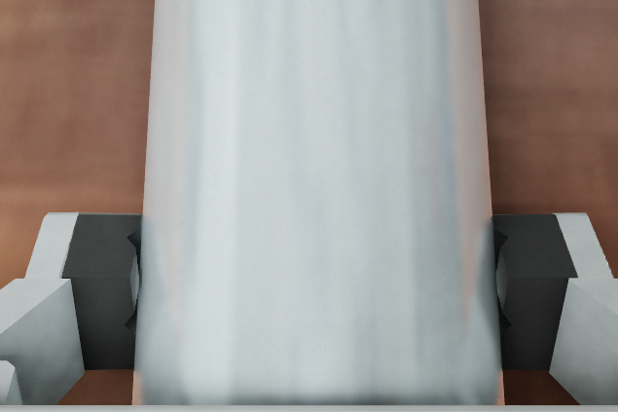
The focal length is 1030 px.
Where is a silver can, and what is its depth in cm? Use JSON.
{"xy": [343, 96], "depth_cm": 13.3}
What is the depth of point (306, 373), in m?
0.12
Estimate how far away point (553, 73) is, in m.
0.20
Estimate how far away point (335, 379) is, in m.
0.12
